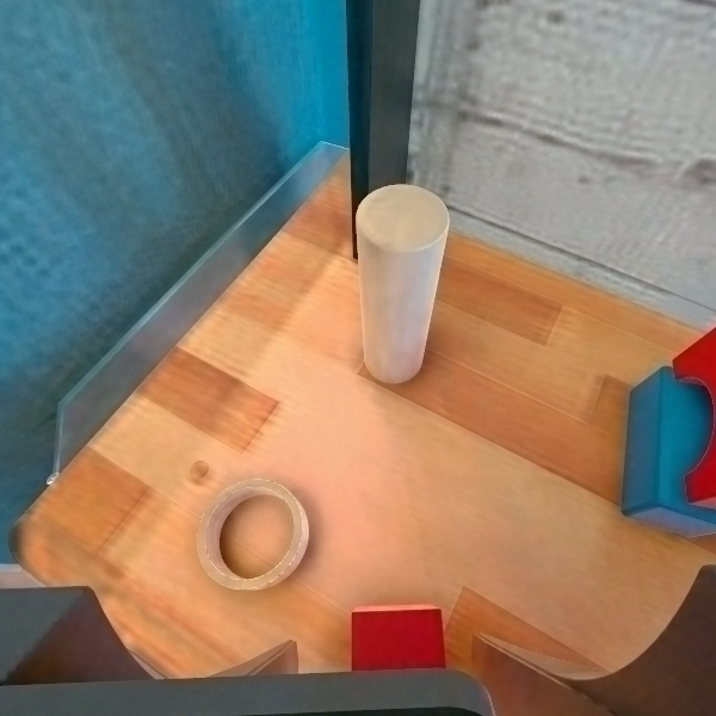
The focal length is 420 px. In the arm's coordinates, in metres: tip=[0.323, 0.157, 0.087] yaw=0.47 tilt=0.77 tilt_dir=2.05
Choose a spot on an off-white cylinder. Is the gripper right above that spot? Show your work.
Off-white cylinder: at (402, 301)
Where the gripper would land: (384, 641)
Error right in the image ≈ 0.009 m
Error up in the image ≈ 0.105 m
Image right, in the arm's axes = (cos(yaw), sin(yaw)) = (cos(0.47), sin(0.47)) = (0.892, 0.453)
Image up, in the arm's axes = (-sin(yaw), cos(yaw)) = (-0.453, 0.892)
Move = error right · image right + error up · image up = 0.009 · (0.892, 0.453) + 0.105 · (-0.453, 0.892) = (-0.040, 0.098) m
Goal = tip + move = (0.323, 0.157) + (-0.040, 0.098) = (0.283, 0.255) m
Distance to move = √((-0.040)² + 0.098²) = 0.106 m
Lined up (within 0.02 m)? 0.106 ≥ 0.02, so no
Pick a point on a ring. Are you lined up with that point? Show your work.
Ring: at (210, 545)
Where the gripper would land: (384, 641)
Error right in the image ≈ -0.066 m
Error up in the image ≈ 0.034 m
Image right, in the arm's axes = (cos(yaw), sin(yaw)) = (cos(0.47), sin(0.47)) = (0.892, 0.453)
Image up, in the arm's axes = (-sin(yaw), cos(yaw)) = (-0.453, 0.892)
Move = error right · image right + error up · image up = -0.066 · (0.892, 0.453) + 0.034 · (-0.453, 0.892) = (-0.074, 0.000) m
Goal = tip + move = (0.323, 0.157) + (-0.074, 0.000) = (0.249, 0.157) m
Distance to move = √((-0.074)² + 0.000²) = 0.074 m
Lined up (within 0.02 m)? 0.074 ≥ 0.02, so no
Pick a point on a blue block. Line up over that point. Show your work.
Blue block: at (653, 483)
Where the gripper would land: (384, 641)
Error right in the image ≈ 0.102 m
Error up in the image ≈ 0.050 m
Image right, in the arm's axes = (cos(yaw), sin(yaw)) = (cos(0.47), sin(0.47)) = (0.892, 0.453)
Image up, in the arm's axes = (-sin(yaw), cos(yaw)) = (-0.453, 0.892)
Move = error right · image right + error up · image up = 0.102 · (0.892, 0.453) + 0.050 · (-0.453, 0.892) = (0.068, 0.091) m
Goal = tip + move = (0.323, 0.157) + (0.068, 0.091) = (0.391, 0.248) m
Distance to move = √(0.068² + 0.091²) = 0.114 m
Already lined up (within 0.02 m)? 0.114 ≥ 0.02, so no
